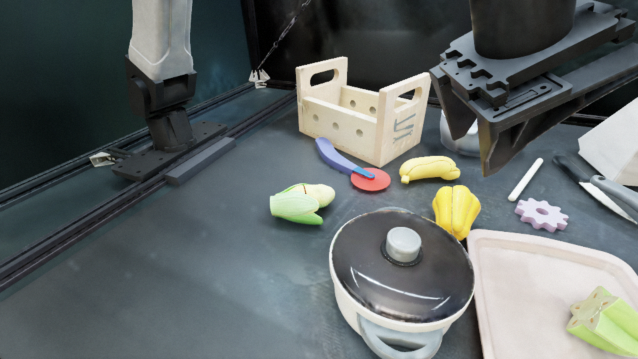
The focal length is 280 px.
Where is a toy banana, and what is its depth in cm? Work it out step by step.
Pixel: (420, 167)
Edges: (399, 171), (455, 166)
Size in the image = √((455 − 399)² + (171 − 166)²) = 56 px
Real size ≈ 8.0 cm
Depth = focal length × real size / size in the image = 280 × 8.0 / 56 = 40.0 cm
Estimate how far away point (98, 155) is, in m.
0.476
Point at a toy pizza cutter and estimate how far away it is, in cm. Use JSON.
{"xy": [364, 181], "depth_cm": 41.2}
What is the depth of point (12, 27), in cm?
40.0
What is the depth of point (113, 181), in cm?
44.5
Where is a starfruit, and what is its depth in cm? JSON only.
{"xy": [602, 312], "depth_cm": 21.2}
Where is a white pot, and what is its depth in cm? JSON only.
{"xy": [398, 336], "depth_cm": 18.9}
